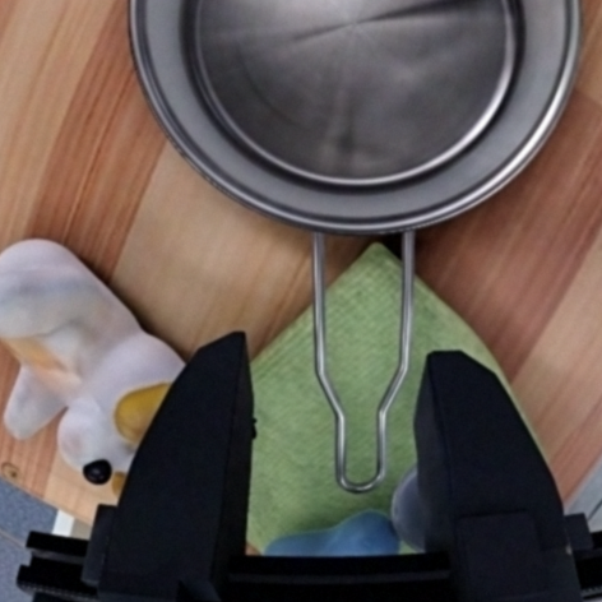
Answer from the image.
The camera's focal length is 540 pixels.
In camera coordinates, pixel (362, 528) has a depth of 5.5in.
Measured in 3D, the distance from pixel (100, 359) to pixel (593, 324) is 5.4in.
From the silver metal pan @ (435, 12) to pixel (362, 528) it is 5.4in.
